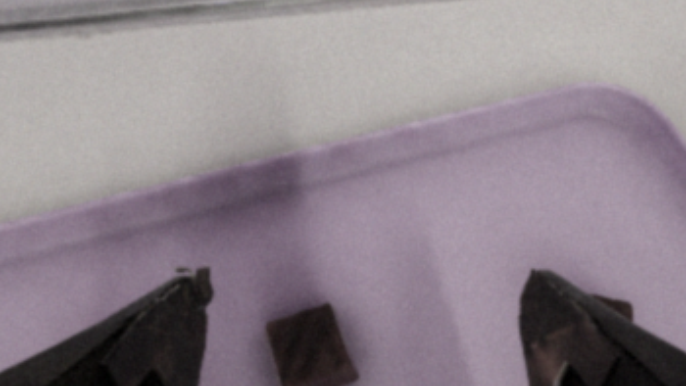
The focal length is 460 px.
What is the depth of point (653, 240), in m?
0.19
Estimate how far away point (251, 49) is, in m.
0.23
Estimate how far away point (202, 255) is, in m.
0.17
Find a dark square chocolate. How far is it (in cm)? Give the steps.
Location: (320, 365)
Endpoints: (272, 365), (346, 341)
Apparent size = sqrt((346 - 272)^2 + (365 - 341)^2) = 78 px
True size: about 2.4 cm
Distance = focal length * true size / apparent size = 460 * 2.4 / 78 = 14.2 cm
